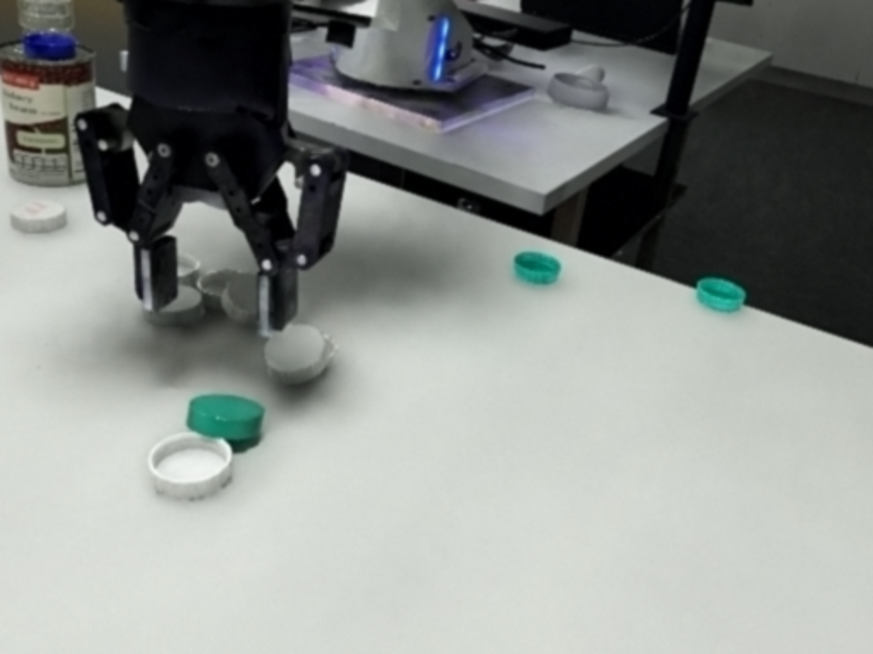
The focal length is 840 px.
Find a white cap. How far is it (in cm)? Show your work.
Pixel: (181, 467)
Opposite edges: (150, 465), (229, 465)
Size in the image = 229 - 150 = 79 px
Actual size ~ 4.2 cm
Depth = focal length * actual size / size in the image = 840 * 4.2 / 79 = 44.7 cm
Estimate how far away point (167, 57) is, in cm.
36.2
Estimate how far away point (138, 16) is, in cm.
36.0
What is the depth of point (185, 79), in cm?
36.7
